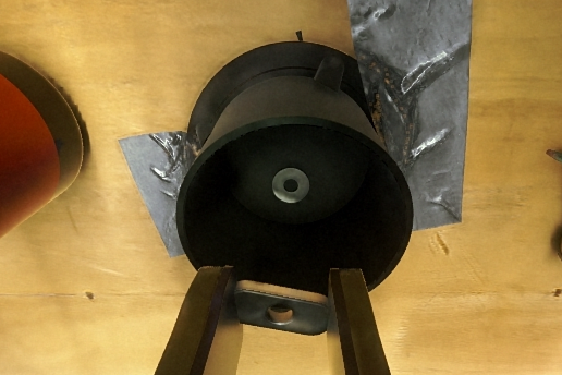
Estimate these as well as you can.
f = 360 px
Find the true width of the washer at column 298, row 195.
About 19 mm

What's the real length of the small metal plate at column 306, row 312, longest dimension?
About 20 mm

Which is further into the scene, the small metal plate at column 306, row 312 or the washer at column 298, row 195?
The washer

